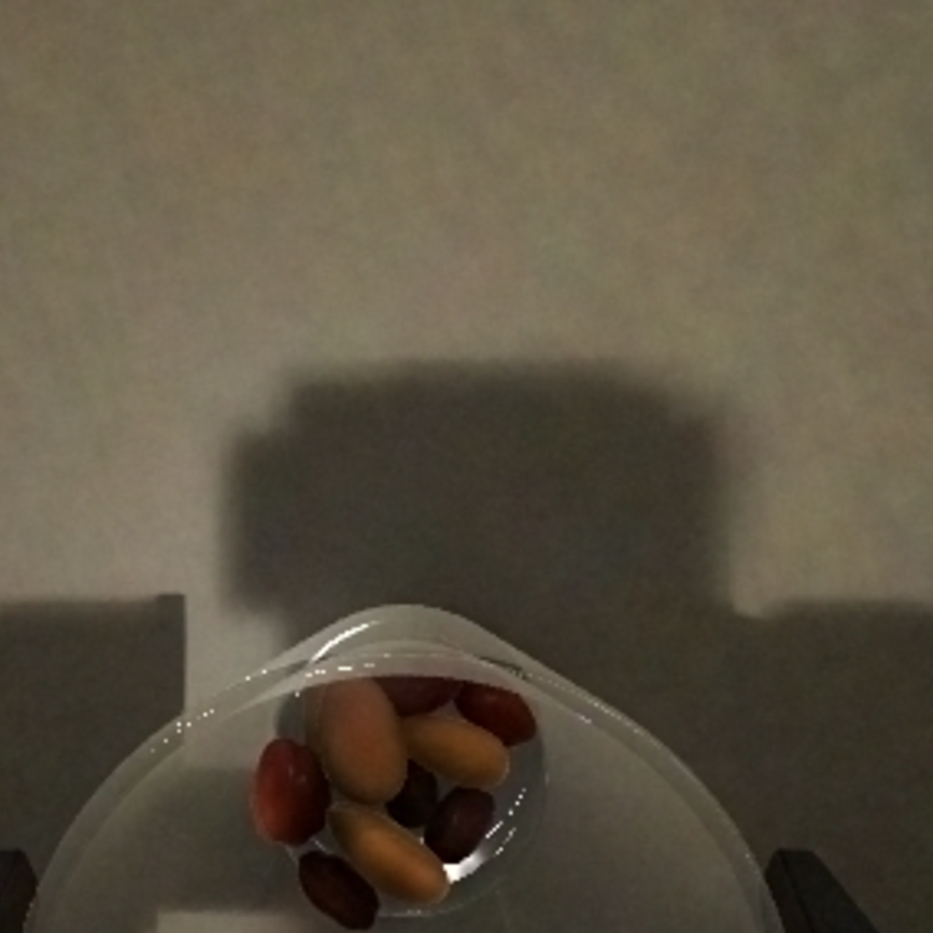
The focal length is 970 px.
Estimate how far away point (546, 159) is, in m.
0.172
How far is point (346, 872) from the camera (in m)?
0.155
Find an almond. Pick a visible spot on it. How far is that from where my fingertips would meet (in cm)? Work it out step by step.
Where the fingertips would meet: pixel (399, 869), depth ≈ 11.4 cm
Almond: pixel (366, 842), depth ≈ 14.8 cm
Forward = object depth - fingertip depth = 14.8 - 11.4 = 3.4 cm
Right of the fingertips ≈ -0.5 cm
Down from the fingertips ≈ 1.1 cm
Straight-line distance = sqrt(forward^2 + right^2 + down^2) = sqrt(3.4^2 + (-0.5)^2 + 1.1^2) = 3.6 cm
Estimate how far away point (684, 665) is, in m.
0.176
